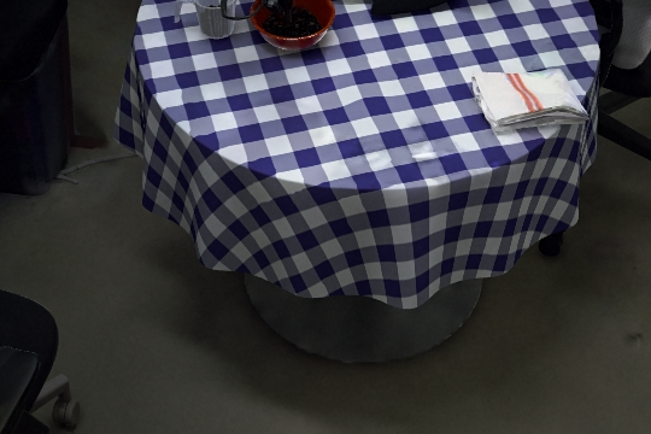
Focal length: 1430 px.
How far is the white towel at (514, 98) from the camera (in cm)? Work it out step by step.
Physical span ~ 18.4 cm
Endpoints: (477, 102), (575, 92)
Span in pixels = sqrt((575 - 477)**2 + (102 - 92)**2) = 99 px
Distance from the camera = focal length * physical span / span in pixels = 1430 * 18.4 / 99 = 265.8 cm
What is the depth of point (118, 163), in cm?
359.7
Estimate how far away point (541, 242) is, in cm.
339.0
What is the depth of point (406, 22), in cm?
284.1
